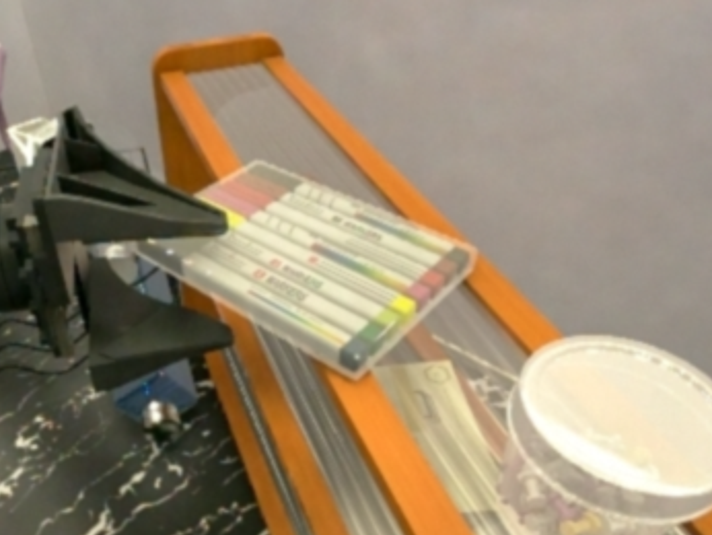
(1) Taking the spot at [212, 155] as the closer one, how much farther is the spot at [204, 17] in millimetres? Number only.
Solution: 327
(2) Report the depth value at the spot at [383, 490]. (in millimetres) Number only.
Solution: 223
(3) what depth is the spot at [161, 9] at
(in millimetres) Number only.
Solution: 767
(4) Guess how far the spot at [167, 151] is from the lens. (in millimetres) Number only.
Solution: 545
(5) Depth check: is the spot at [342, 25] in front of the spot at [659, 46] from the camera's point of view? (yes/no)
Solution: No.
(6) What is the true 3D distance from the spot at [212, 155] to the spot at [204, 17] in millimetres? Number only.
Solution: 397
(7) For the log: distance between the spot at [342, 25] and the spot at [383, 490] in millimetres? Number only.
Solution: 507
